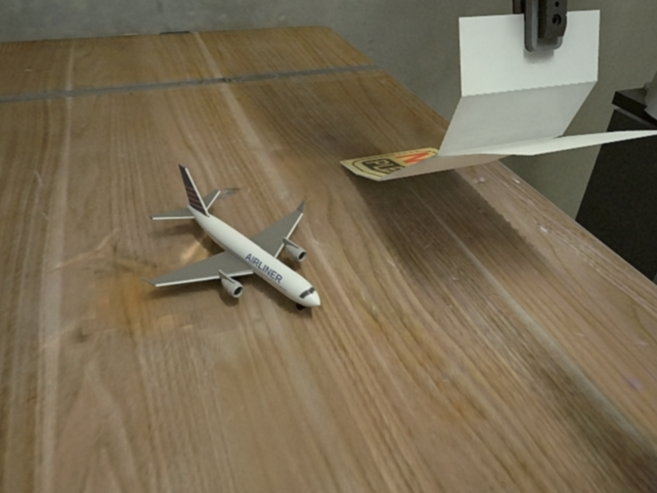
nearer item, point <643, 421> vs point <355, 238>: point <643, 421>
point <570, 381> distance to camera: 30.1 centimetres
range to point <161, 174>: 48.2 centimetres
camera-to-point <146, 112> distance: 58.9 centimetres
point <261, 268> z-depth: 34.7 centimetres
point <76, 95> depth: 62.4 centimetres
